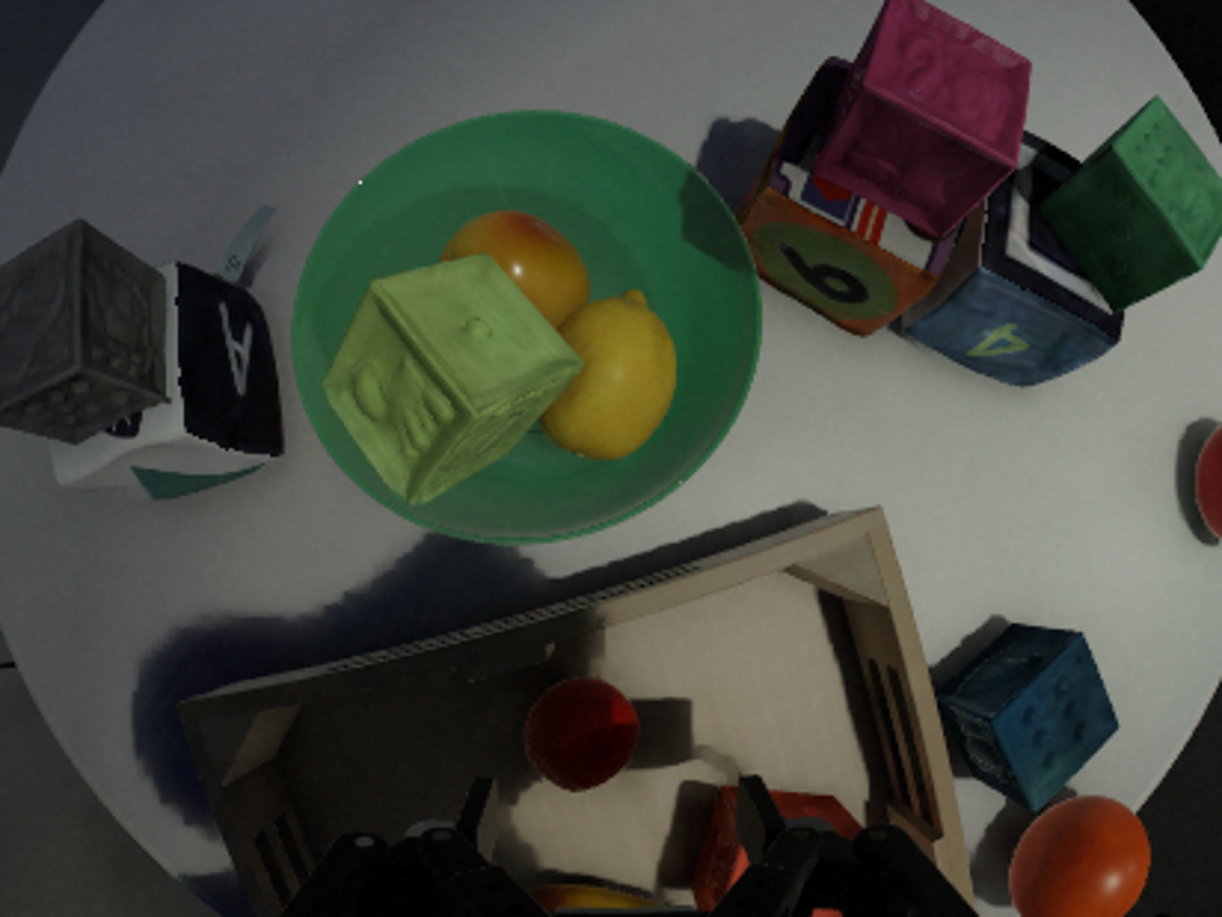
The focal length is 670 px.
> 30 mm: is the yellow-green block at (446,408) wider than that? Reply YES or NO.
YES
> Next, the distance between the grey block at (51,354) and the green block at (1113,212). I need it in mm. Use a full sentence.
The actual distance between the grey block at (51,354) and the green block at (1113,212) is close to 361 mm.
